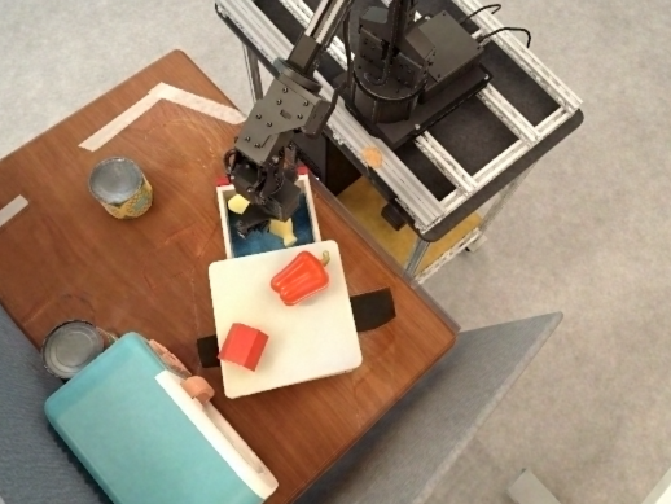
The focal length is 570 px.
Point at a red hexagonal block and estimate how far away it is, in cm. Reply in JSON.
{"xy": [246, 349], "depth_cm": 57.5}
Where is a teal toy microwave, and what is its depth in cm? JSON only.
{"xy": [196, 470], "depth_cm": 52.5}
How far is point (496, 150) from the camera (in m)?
0.872
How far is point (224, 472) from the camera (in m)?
0.527
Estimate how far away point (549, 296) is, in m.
1.489
